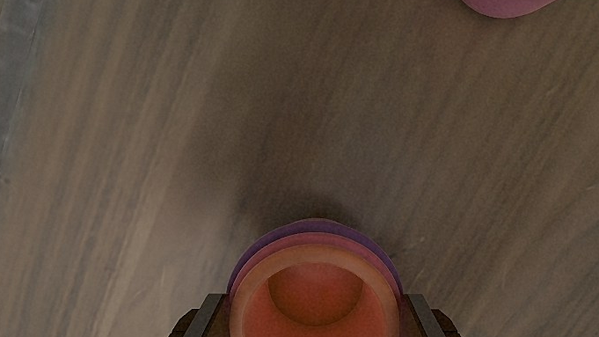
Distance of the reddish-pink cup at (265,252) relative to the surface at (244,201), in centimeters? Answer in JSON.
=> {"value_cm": 5.3}
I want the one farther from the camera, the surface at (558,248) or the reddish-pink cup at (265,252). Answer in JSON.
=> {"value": "surface at (558,248)"}
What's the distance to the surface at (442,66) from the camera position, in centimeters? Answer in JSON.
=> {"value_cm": 13.9}
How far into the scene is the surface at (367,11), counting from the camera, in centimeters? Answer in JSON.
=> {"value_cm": 14.0}
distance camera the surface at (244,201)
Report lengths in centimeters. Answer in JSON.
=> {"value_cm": 15.0}
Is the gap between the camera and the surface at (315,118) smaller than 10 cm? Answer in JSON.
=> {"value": false}
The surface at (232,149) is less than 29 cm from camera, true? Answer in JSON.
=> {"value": true}
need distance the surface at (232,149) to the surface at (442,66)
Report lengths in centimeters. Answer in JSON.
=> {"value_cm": 10.6}
